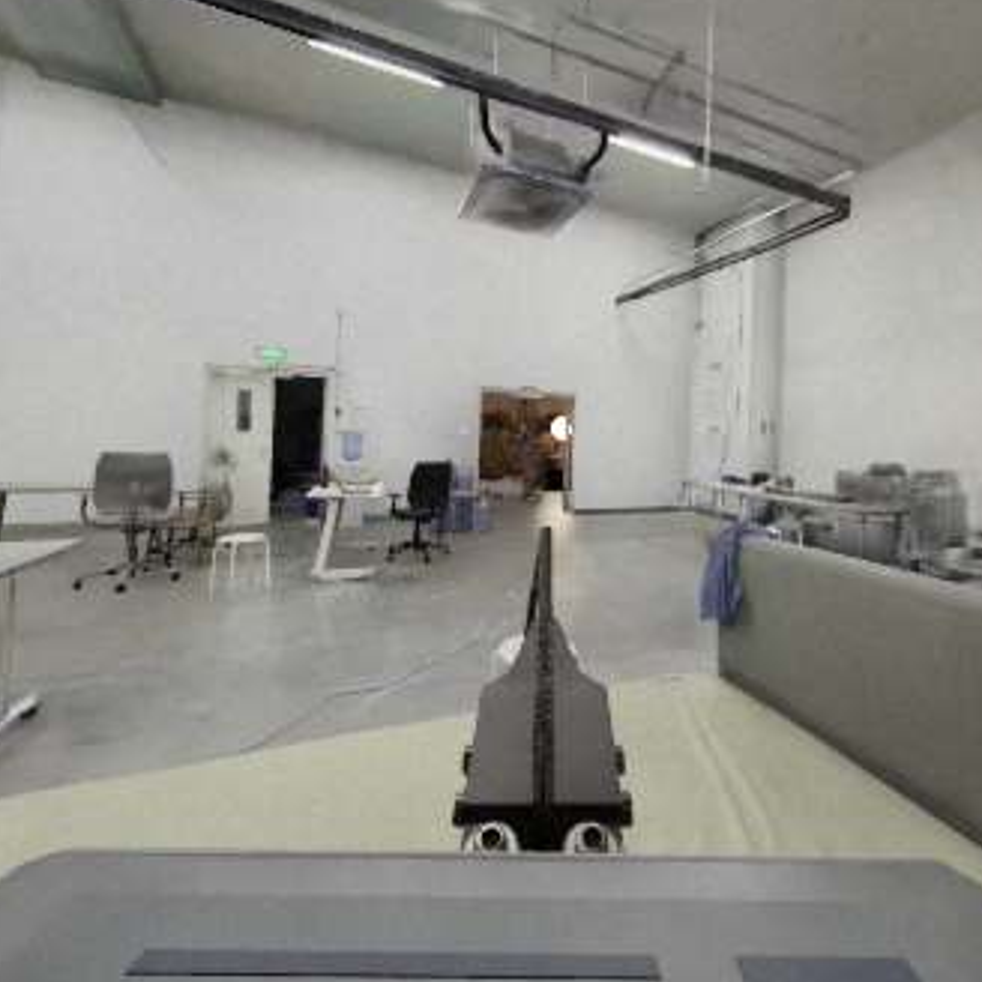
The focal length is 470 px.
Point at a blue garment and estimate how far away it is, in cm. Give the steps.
Pixel: (726, 573)
Edges: (706, 619), (751, 523)
Span in the image = sqrt((751 - 706)^2 + (619 - 523)^2) = 106 px
Physical span: about 36.3 cm
Distance from the camera = focal length * physical span / span in the image = 470 * 36.3 / 106 = 161.0 cm
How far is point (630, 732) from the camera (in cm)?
132.0
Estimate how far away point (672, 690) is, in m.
1.559
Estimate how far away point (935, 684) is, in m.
1.042
